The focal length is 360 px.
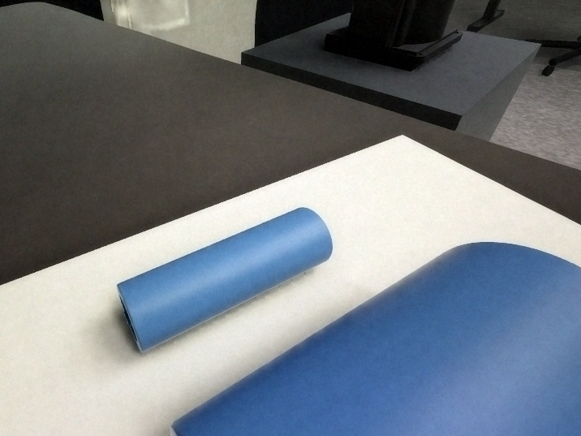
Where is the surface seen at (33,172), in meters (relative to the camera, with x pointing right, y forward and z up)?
(-0.101, 0.121, 0.018)

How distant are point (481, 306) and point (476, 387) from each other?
0.47 inches

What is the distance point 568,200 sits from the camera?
0.144 meters

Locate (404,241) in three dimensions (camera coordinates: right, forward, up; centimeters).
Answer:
(2.9, 11.0, -0.6)

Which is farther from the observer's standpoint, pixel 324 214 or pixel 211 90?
pixel 211 90

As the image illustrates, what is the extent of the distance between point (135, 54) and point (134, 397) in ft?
0.750

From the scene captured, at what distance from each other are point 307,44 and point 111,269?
230mm

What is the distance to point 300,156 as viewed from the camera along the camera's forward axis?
148mm

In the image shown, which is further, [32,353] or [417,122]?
[417,122]

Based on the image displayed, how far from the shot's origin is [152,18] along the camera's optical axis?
2.650 feet

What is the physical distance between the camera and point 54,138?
0.458ft

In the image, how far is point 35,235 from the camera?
99mm

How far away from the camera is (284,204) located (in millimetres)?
115

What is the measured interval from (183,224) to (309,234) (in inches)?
1.53

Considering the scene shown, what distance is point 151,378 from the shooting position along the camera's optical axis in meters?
0.070

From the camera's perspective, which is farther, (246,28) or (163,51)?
(246,28)

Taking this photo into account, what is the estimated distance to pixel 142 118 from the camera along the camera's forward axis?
0.523 ft
